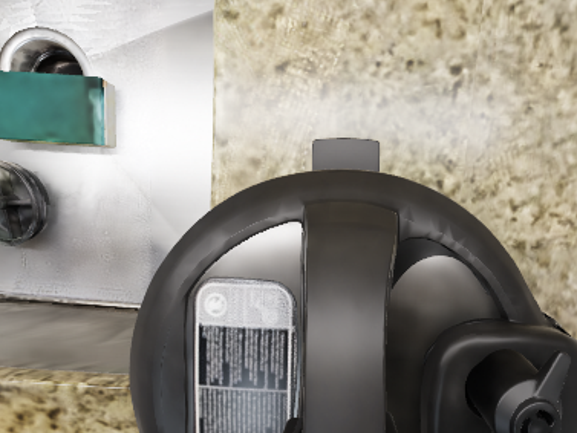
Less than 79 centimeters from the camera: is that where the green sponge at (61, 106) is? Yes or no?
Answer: Yes.
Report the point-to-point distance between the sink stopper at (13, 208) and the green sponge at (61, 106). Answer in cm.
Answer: 13.9 centimeters.
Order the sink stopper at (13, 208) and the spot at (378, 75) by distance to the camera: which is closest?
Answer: The spot at (378, 75).
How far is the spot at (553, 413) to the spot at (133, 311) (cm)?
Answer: 42.5 centimeters.
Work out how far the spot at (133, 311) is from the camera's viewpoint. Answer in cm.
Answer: 40.0 centimeters.
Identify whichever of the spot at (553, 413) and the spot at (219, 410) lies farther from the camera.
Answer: The spot at (219, 410).
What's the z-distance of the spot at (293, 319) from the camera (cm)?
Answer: 13.7 centimeters.
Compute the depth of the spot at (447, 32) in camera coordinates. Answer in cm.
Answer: 20.3 centimeters.
